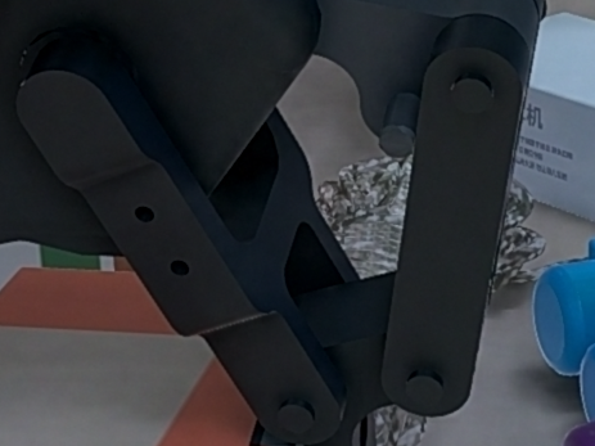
<question>I want the one farther from the camera, the point at (514,126) or the point at (336,172).</question>
<answer>the point at (336,172)</answer>
<question>Which one is farther, camera-wise: the point at (567,113) or the point at (93,234)?</question>
<answer>the point at (567,113)</answer>
<question>How far back from the lens is the point at (567,1)?</question>
<answer>roughly 84.7 cm</answer>
<question>how far is the point at (93,234) from the point at (336,172) in real life</question>
<answer>roughly 37.6 cm</answer>
<question>need distance the point at (59,212) to the point at (514,126)</question>
<answer>roughly 6.2 cm</answer>
<question>What's the camera's distance to the point at (444,234)?</question>
<answer>roughly 29.1 cm</answer>
<question>Report the depth value at the point at (59,212).</question>
<answer>roughly 30.3 cm</answer>
